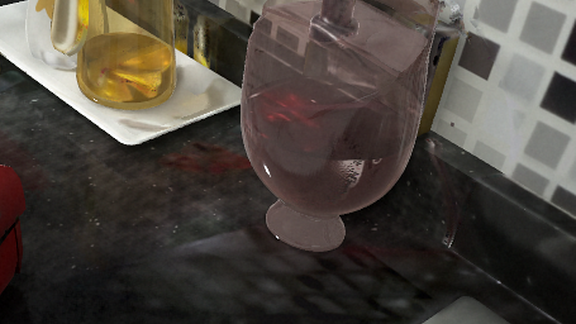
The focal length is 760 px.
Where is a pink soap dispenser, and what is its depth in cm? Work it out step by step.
Position in the image: (310, 156)
Endpoints: (241, 87), (420, 120)
Apparent span = sqrt((420 - 241)**2 + (120 - 87)**2) = 182 px
True span ~ 11.1 cm
Distance from the camera = focal length * true span / apparent span = 760 * 11.1 / 182 = 46.4 cm
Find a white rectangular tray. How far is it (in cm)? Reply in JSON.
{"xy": [123, 125], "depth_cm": 59.3}
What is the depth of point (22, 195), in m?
0.416
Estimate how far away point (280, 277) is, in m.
0.487
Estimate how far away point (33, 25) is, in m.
0.642
